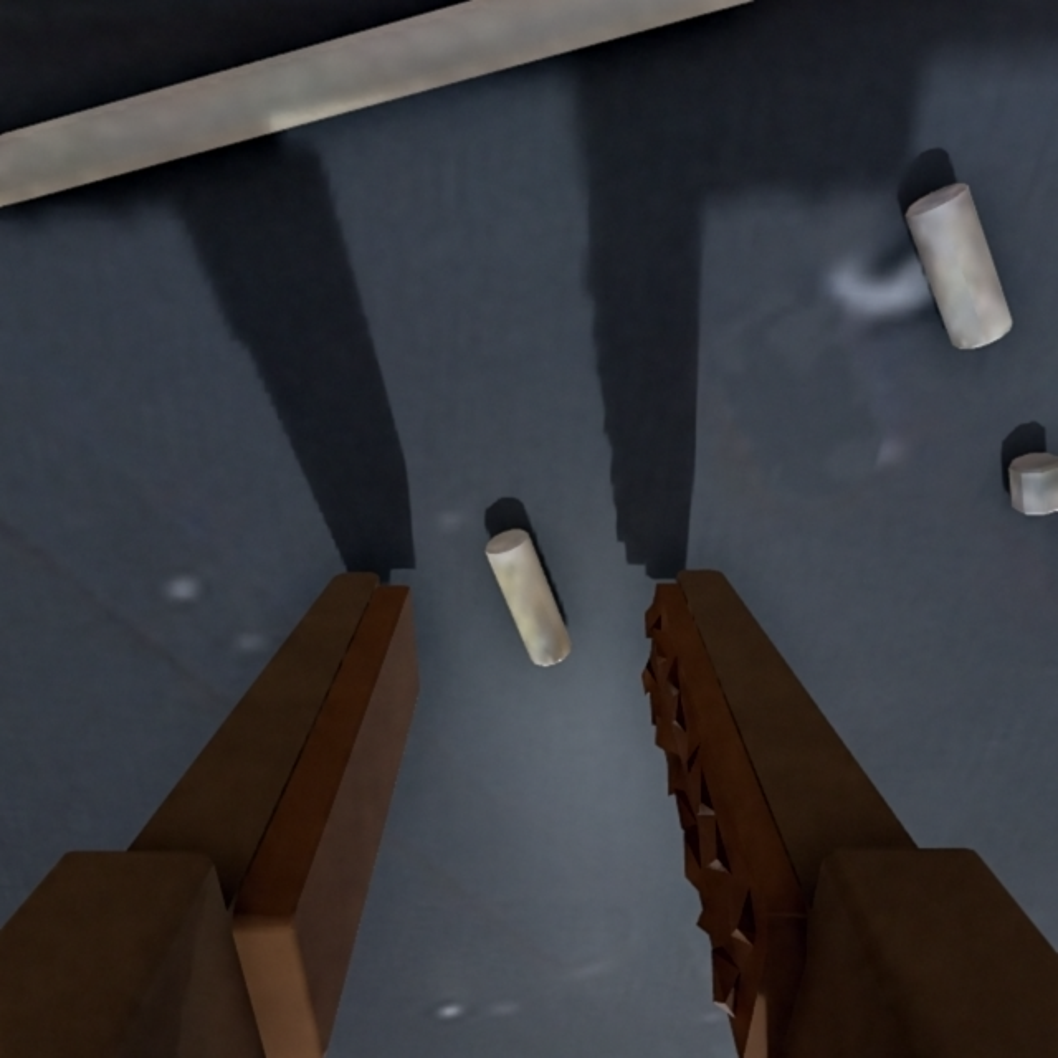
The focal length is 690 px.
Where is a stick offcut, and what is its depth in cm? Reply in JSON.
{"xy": [523, 589], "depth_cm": 7.1}
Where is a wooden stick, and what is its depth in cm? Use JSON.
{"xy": [485, 50], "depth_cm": 5.3}
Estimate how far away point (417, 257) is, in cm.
6.3
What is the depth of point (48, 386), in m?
0.07
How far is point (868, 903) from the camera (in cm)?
2.9
